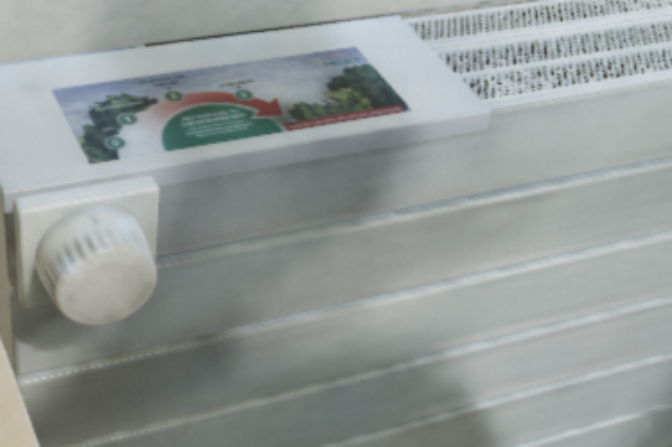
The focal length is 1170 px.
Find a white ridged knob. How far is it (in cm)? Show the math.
Location: (90, 279)
Edge pixels: (70, 213), (123, 319)
Apparent size = √((123 - 70)² + (319 - 213)²) = 119 px
True size ≈ 6.6 cm
Depth = focal length × true size / apparent size = 1170 × 6.6 / 119 = 64.9 cm
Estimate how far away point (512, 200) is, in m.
0.78
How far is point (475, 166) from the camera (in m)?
0.74
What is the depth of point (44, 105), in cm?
67.8
